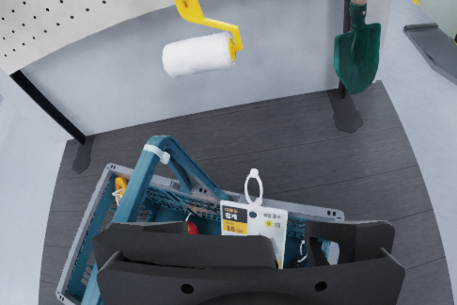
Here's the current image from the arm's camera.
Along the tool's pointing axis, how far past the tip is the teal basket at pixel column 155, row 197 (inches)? 8
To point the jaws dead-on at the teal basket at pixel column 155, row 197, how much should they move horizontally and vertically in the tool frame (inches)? 5 to the left and 2 down
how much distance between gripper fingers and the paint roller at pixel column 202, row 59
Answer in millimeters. 183
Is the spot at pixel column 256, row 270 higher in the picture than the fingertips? no
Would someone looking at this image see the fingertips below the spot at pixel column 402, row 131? yes
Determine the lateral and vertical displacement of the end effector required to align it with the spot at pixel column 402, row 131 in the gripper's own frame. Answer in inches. 11 to the right and 2 up
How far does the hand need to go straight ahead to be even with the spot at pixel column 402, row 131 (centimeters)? 26
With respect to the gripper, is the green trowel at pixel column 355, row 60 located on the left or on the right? right
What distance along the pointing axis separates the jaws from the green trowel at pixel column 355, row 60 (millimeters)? 123
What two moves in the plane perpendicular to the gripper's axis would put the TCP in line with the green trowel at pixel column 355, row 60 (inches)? 5 to the right and 5 up
